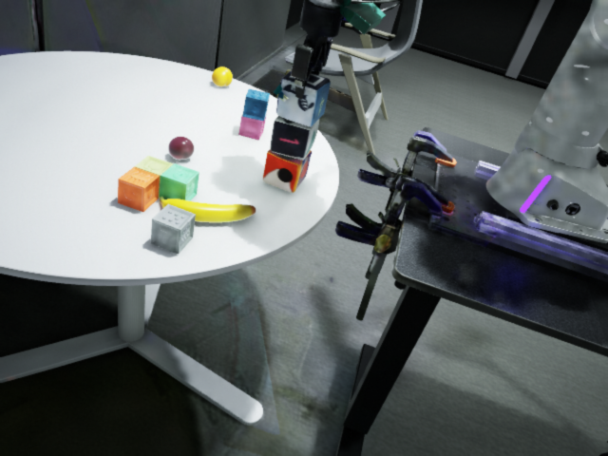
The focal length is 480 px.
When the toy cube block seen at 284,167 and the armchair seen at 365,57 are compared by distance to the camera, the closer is the toy cube block.
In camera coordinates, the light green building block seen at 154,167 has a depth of ninety-two centimetres.
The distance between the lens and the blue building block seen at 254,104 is one hundred seventeen centimetres.
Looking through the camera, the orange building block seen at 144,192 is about eighty-six centimetres away.
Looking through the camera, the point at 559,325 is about sixty-eight centimetres away.
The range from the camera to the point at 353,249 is two hundred twenty centimetres.
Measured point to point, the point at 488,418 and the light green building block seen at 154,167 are one hundred thirty-six centimetres apart.
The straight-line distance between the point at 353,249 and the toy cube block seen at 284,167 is one hundred twenty-three centimetres.
